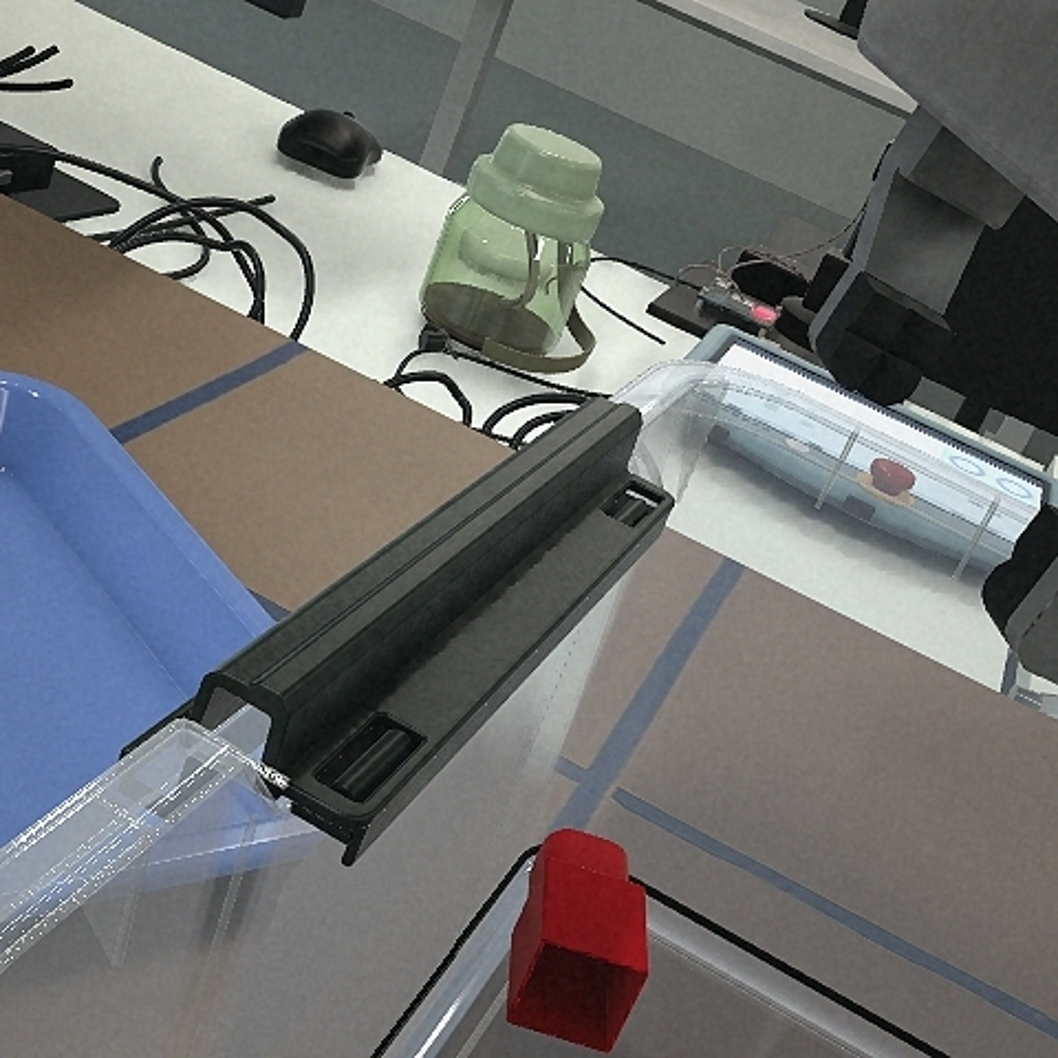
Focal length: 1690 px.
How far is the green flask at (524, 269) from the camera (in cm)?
114.9
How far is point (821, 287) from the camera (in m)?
1.42
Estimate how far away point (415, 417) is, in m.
0.82
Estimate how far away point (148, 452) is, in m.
0.69
